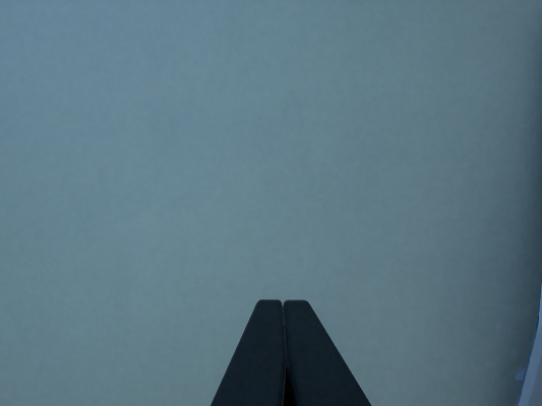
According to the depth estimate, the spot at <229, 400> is 79 mm from the camera.
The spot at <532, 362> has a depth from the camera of 198 mm.
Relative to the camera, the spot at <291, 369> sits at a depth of 84 mm.
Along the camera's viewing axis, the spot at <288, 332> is 91 mm out.
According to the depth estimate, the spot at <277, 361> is 85 mm from the camera.
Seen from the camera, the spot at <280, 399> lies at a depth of 79 mm.
